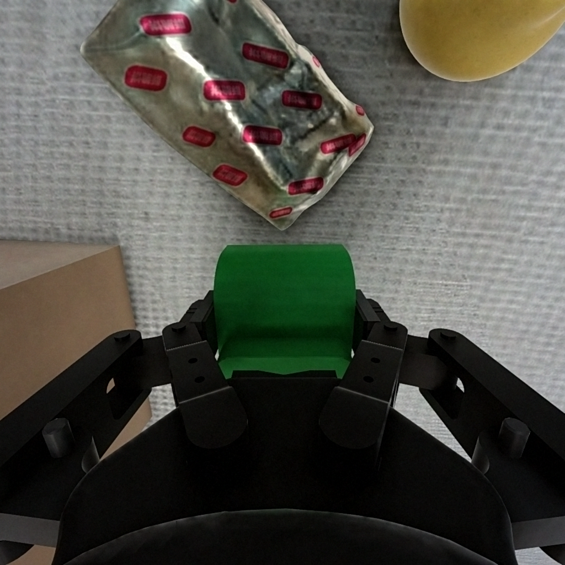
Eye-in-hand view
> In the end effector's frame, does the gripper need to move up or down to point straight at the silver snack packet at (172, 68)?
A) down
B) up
B
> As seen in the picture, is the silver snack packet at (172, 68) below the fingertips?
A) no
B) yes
A
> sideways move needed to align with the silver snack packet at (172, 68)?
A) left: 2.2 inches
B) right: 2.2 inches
A
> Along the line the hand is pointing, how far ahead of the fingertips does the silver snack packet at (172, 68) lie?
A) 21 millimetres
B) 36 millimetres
B
